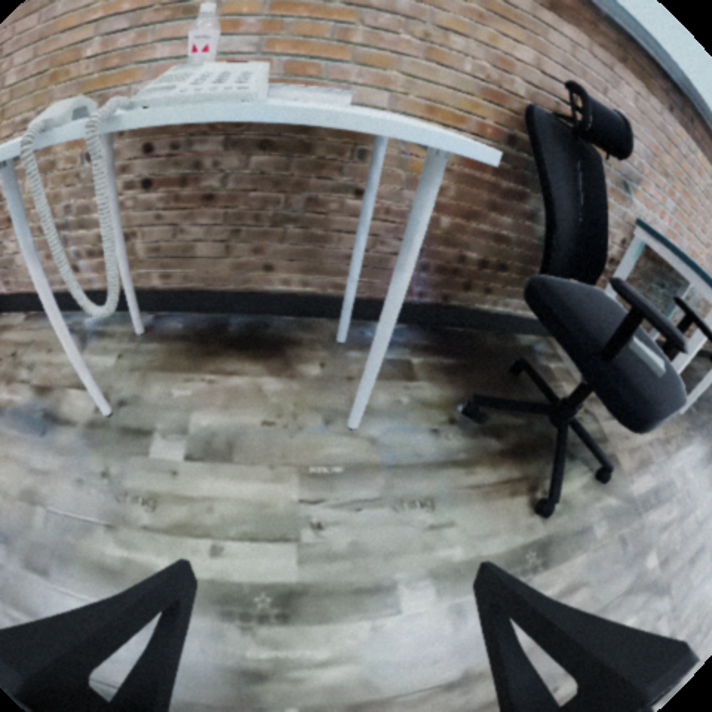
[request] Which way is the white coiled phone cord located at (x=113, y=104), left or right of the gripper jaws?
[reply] left
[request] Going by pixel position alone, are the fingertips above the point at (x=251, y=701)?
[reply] yes
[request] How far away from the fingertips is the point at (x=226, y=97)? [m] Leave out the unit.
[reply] 0.445
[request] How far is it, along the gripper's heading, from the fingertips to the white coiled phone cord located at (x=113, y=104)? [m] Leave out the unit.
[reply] 0.191
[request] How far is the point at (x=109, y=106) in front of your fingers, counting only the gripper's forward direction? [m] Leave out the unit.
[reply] 0.186
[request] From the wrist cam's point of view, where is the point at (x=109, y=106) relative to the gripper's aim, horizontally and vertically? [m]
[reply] 0.242 left; 0.308 up
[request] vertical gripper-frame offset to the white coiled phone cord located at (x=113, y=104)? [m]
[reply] 0.312 up
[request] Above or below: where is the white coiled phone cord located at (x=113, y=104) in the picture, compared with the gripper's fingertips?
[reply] above
